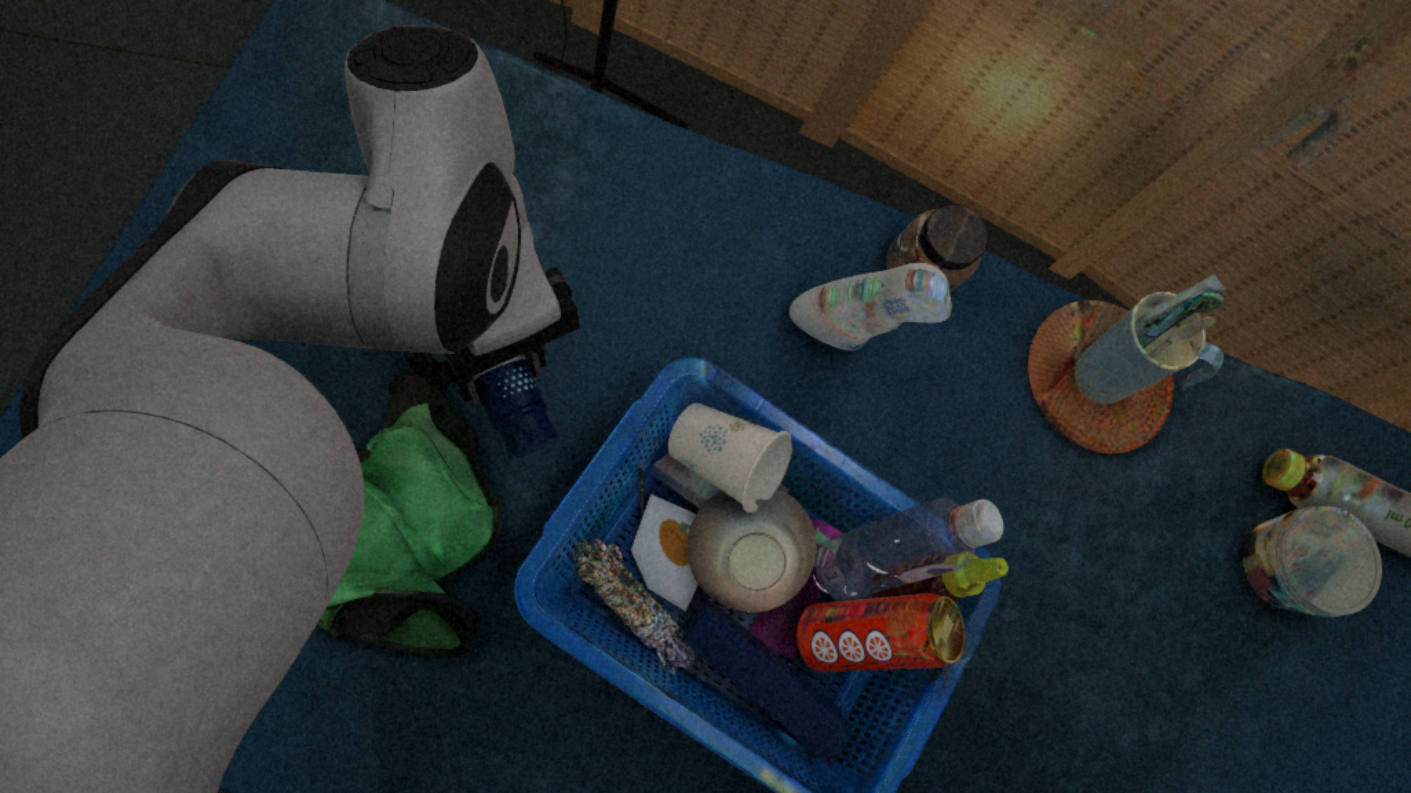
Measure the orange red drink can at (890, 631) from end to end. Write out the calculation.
Real span ≈ 14.5 cm
Edges: (796, 635), (964, 629)
Apparent span = sqrt((964 - 796)^2 + (635 - 629)^2) = 168 px
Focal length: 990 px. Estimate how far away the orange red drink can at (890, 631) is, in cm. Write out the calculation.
Depth = focal length * real span / apparent span = 990 * 14.5 / 168 = 85.4 cm
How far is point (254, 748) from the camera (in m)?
0.825
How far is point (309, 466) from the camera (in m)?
0.331
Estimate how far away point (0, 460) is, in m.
0.295
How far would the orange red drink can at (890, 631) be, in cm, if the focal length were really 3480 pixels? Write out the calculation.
Depth = focal length * real span / apparent span = 3480 * 14.5 / 168 = 300.4 cm
